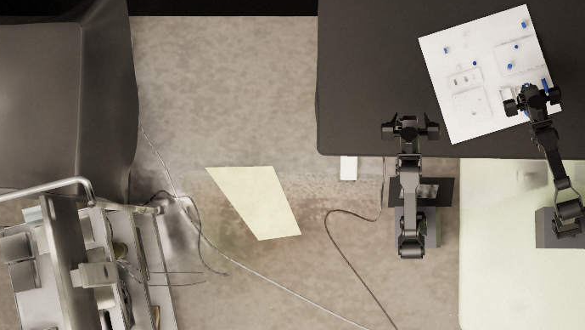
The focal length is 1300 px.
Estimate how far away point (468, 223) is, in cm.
495.3
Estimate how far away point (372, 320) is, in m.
5.256
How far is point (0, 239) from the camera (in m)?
4.484
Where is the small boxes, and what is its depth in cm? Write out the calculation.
Position in the image: (25, 250)
Endpoints: (0, 250), (33, 244)
Apparent size = √((33 − 0)² + (250 − 244)²) = 34 px
True size ≈ 11.1 cm
Distance from the camera = focal length × true size / apparent size = 1300 × 11.1 / 34 = 424.4 cm
